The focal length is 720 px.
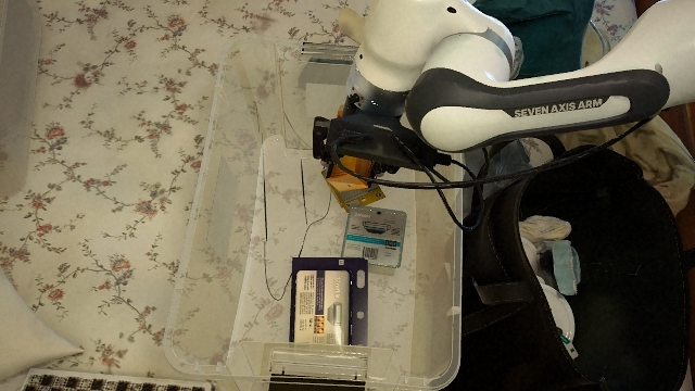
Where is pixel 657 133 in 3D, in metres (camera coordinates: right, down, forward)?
(0.522, -0.105, 1.208)

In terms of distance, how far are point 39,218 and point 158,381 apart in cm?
37.5

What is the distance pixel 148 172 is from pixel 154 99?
0.542ft

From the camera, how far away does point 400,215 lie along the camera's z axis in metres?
1.254

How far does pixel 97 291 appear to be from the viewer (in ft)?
3.951

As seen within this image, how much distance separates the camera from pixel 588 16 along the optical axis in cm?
127.6

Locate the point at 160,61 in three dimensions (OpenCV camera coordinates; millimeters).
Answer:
(-380, -272, 1454)

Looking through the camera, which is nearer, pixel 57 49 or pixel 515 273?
pixel 515 273

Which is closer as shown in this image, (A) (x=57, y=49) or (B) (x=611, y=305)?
(B) (x=611, y=305)

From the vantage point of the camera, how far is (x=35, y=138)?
4.471ft

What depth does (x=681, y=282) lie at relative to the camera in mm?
1012

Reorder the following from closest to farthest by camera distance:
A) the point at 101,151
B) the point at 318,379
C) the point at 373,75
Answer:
the point at 373,75 → the point at 318,379 → the point at 101,151

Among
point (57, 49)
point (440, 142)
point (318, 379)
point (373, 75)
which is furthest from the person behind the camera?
point (57, 49)

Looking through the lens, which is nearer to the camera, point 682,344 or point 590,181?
point 682,344

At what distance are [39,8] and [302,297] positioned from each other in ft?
2.846

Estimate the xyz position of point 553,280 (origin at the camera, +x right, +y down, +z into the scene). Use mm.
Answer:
(337, 140, 1174)

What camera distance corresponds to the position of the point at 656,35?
693mm

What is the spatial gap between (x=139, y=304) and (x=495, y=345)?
1.920ft

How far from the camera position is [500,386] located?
1.002 meters

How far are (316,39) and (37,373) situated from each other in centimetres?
82.3

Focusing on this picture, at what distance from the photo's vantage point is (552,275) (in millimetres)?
1173

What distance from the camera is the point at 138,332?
1.168 metres

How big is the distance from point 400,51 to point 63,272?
2.444 feet
